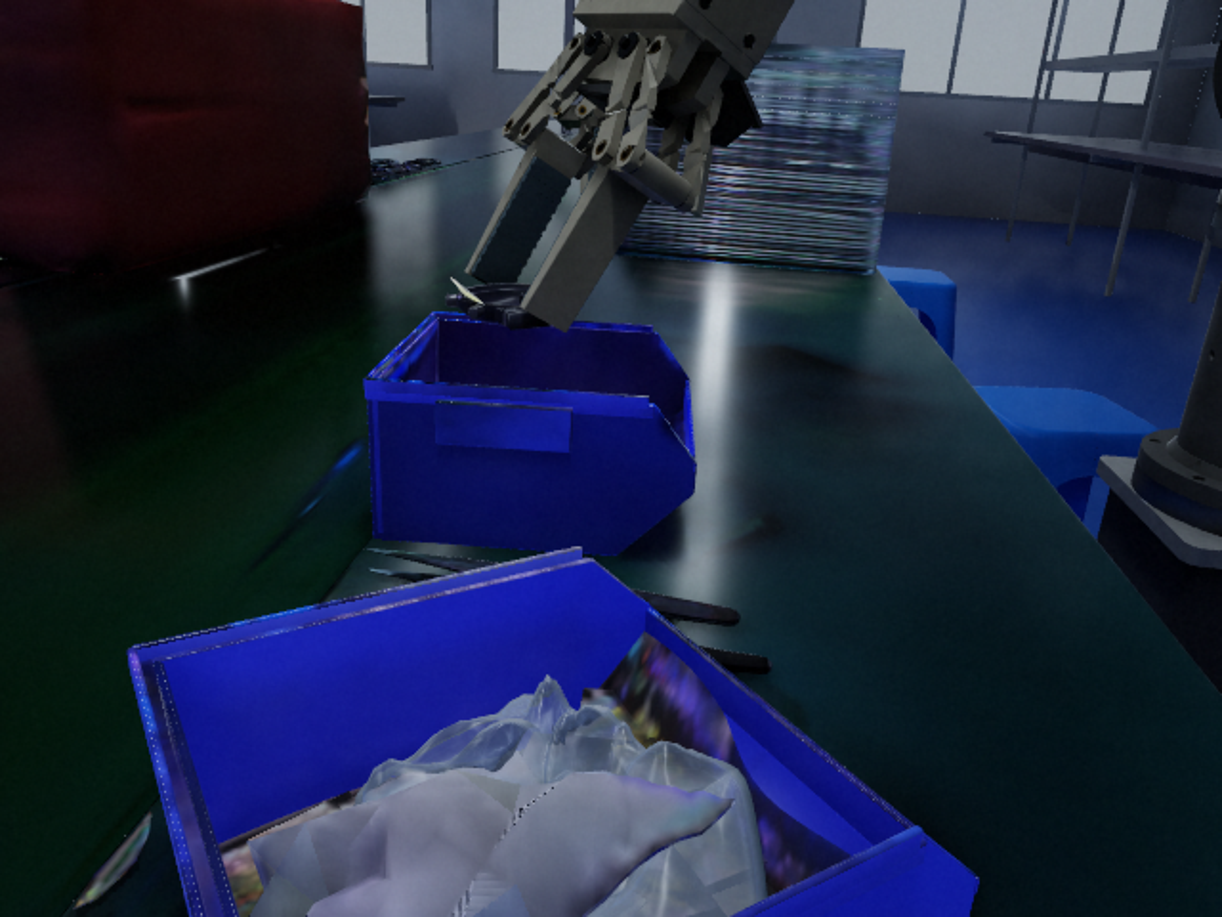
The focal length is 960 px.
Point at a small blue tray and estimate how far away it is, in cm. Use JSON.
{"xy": [455, 455], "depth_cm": 34.6}
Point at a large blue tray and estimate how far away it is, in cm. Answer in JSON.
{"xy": [230, 723], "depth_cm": 19.2}
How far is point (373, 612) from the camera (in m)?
0.201
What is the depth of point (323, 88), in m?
1.070
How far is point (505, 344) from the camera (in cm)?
44.0
